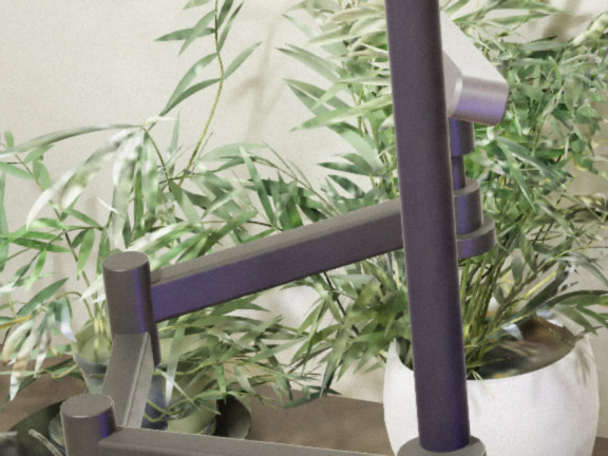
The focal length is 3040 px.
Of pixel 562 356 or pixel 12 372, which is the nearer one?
pixel 562 356

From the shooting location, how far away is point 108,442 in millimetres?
1691

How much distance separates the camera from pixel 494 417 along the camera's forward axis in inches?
92.00

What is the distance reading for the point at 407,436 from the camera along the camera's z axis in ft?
7.796

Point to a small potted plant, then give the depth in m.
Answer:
(133, 157), 2.432 m

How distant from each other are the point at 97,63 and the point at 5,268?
0.257 metres

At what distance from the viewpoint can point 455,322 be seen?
159.0 centimetres

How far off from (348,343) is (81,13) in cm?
44.5

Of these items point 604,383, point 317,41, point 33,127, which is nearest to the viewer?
point 317,41

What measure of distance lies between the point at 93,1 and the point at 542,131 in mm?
441

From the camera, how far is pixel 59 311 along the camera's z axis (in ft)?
8.647

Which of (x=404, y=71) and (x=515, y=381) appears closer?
(x=404, y=71)

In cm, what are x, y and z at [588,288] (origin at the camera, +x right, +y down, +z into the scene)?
(24.0, 5.1, 256.4)

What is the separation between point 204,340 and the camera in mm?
2634

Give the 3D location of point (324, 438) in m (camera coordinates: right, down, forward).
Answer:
(0.018, 0.182, 2.638)

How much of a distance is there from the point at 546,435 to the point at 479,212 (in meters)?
0.411

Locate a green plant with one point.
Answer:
[519,366]

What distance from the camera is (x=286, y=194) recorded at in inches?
93.76

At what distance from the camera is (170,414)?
2.548 metres
